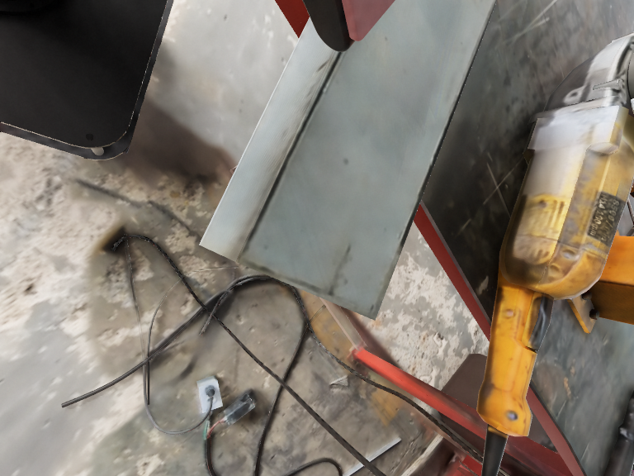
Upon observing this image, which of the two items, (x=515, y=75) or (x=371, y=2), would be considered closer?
(x=371, y=2)

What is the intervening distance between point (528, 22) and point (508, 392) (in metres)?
0.456

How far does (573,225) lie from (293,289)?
3.297 ft

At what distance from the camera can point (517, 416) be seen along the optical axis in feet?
1.114

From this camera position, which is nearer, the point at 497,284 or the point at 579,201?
the point at 579,201

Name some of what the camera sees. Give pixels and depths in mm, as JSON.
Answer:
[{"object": "yellow angle grinder", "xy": [584, 146], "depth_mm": 357}, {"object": "white power socket box", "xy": [203, 402], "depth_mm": 1097}, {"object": "black power cord", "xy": [324, 424], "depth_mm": 572}, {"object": "black cable", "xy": [477, 456], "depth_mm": 802}, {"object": "transparent electrical connector", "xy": [236, 411], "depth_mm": 1154}]

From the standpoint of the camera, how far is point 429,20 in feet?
0.706

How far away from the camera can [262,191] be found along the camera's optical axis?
0.582 ft

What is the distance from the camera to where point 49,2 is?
1.832 ft

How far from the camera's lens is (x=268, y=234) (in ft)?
0.560

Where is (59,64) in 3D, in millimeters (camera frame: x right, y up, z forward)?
(-456, 307, 579)

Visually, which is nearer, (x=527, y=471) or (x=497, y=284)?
(x=497, y=284)

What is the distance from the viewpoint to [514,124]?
42.2 cm

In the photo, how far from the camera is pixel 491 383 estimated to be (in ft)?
1.215

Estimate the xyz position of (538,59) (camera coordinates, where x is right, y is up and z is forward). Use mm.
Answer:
(297, 239, 439)

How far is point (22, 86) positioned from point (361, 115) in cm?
66.7

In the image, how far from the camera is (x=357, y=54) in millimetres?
190

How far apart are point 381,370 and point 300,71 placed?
48.22 inches
